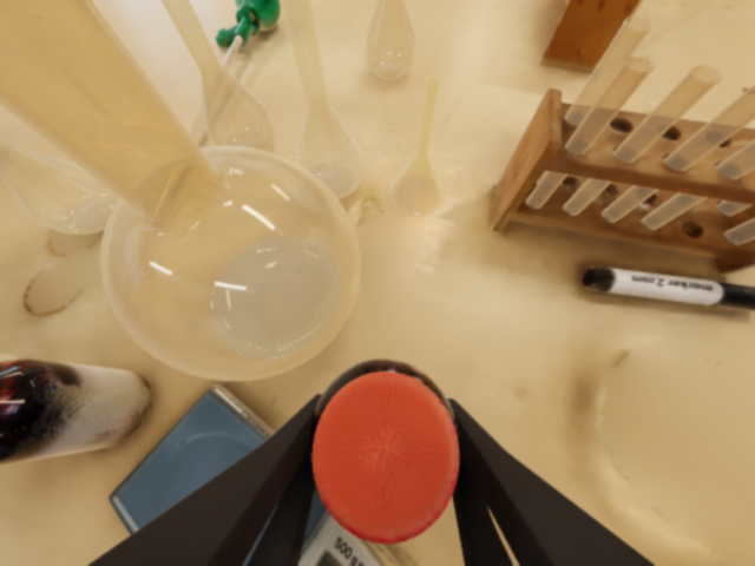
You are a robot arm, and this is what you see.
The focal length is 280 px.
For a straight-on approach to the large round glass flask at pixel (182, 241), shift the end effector seventy-four millimetres left and sixty-one millimetres up.
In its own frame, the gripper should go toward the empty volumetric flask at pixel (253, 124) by one hundred sixteen millimetres left and one hundred twenty-seven millimetres up.
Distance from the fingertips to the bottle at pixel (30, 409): one hundred fifty-six millimetres.
